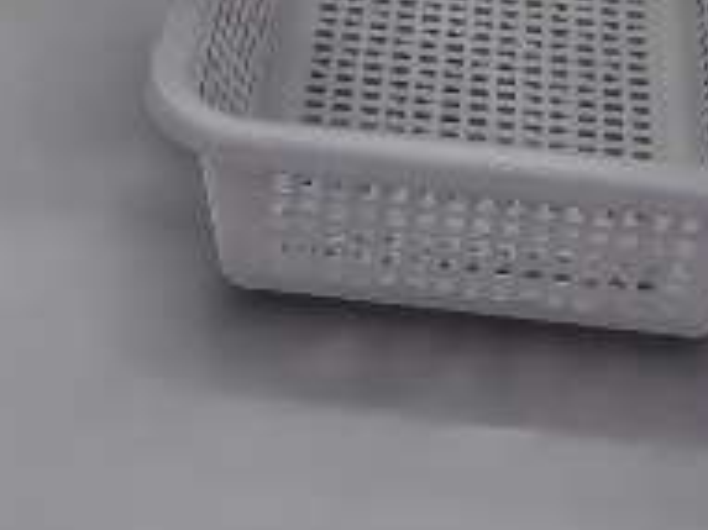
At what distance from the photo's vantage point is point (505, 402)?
0.842 m

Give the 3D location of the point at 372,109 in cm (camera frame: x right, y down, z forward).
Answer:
(0.9, -7.2, 97.4)

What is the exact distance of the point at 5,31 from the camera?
1003mm

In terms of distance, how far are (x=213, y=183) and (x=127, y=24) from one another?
0.213 metres

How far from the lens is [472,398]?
2.763 feet

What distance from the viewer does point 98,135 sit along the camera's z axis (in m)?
0.949

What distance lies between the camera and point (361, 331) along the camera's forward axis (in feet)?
2.842

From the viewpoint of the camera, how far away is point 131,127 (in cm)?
95.5

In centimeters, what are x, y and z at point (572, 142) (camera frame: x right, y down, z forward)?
(10.0, -5.6, 96.4)

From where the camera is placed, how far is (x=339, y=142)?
0.780 m

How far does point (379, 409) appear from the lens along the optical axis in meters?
0.834

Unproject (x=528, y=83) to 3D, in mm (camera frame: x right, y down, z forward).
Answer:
(82, -86, 999)

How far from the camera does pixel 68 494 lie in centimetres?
78.8

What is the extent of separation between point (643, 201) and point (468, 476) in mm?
125

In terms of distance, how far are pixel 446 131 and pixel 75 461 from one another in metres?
0.259
